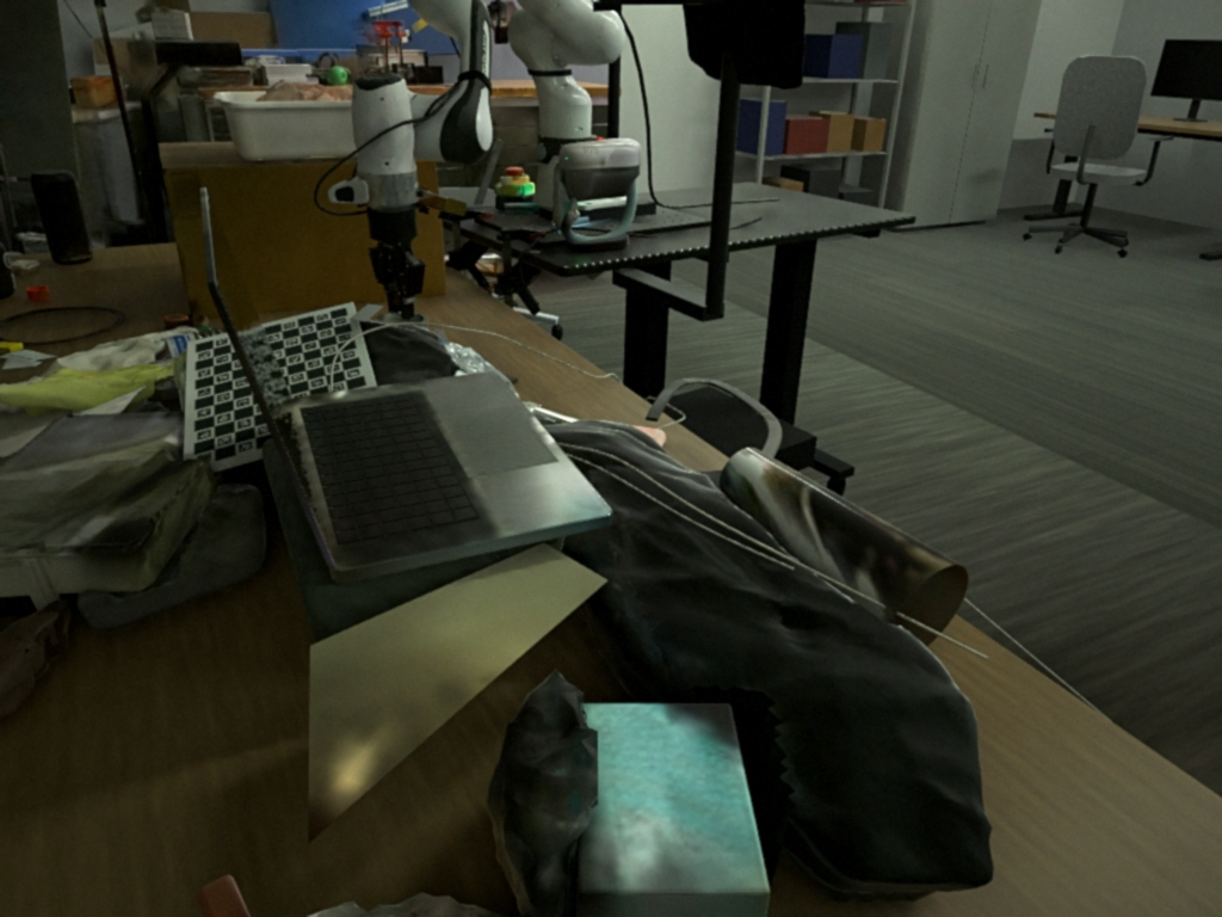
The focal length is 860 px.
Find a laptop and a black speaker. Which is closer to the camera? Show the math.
Laptop: at (383, 511), depth ≈ 70.7 cm
Black speaker: at (68, 228), depth ≈ 182.8 cm
Comparison: 70.7 < 182.8
Closer: laptop
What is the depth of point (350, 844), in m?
0.559
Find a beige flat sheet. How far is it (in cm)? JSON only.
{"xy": [394, 688], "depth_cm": 57.0}
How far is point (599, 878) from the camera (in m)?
0.450
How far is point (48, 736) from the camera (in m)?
0.639
